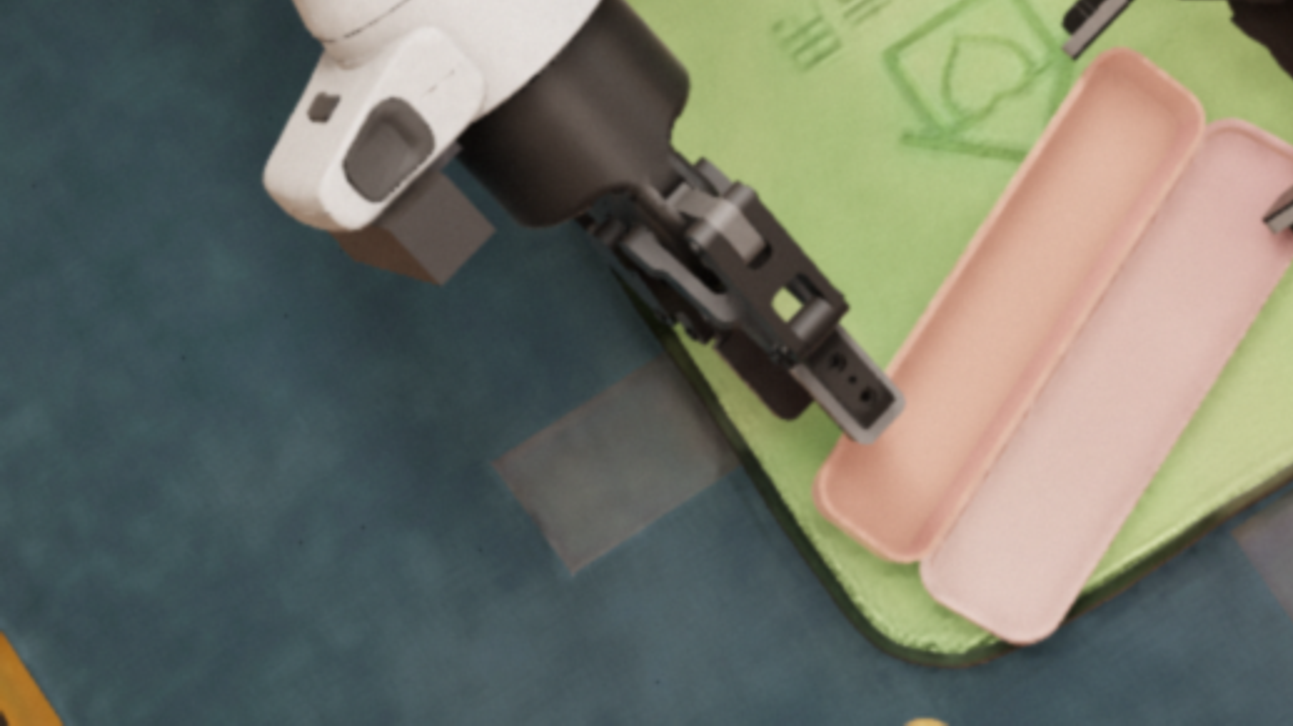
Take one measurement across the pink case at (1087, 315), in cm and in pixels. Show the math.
True span ≈ 19.2 cm
Edge pixels: (921, 575), (1214, 119)
Apparent span = √((1214 − 921)² + (575 − 119)²) = 542 px
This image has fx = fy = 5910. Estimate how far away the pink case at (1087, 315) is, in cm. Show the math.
Depth = focal length × true span ÷ apparent span = 5910 × 19.2 ÷ 542 = 209.4 cm
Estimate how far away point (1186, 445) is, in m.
1.992
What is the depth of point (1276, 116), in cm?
204.1
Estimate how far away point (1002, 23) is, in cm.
207.4
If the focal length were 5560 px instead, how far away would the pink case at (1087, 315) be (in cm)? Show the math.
Depth = focal length × true span ÷ apparent span = 5560 × 19.2 ÷ 542 = 197.0 cm
